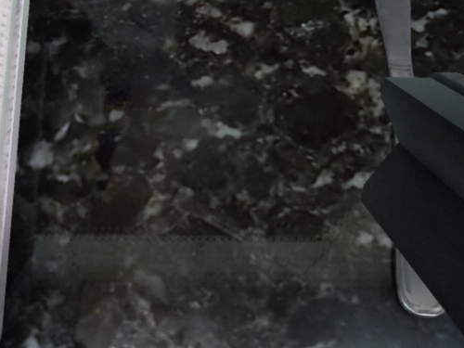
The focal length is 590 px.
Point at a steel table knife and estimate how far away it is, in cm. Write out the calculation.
Location: (398, 50)
Edge pixels: (375, 7), (409, 3)
Apparent size = √((409 - 375)² + (7 - 3)²) = 34 px
Real size ≈ 1.7 cm
Depth = focal length · real size / apparent size = 590 · 1.7 / 34 = 29.5 cm
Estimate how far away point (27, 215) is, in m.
0.246
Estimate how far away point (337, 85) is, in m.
0.273
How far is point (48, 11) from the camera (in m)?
0.284
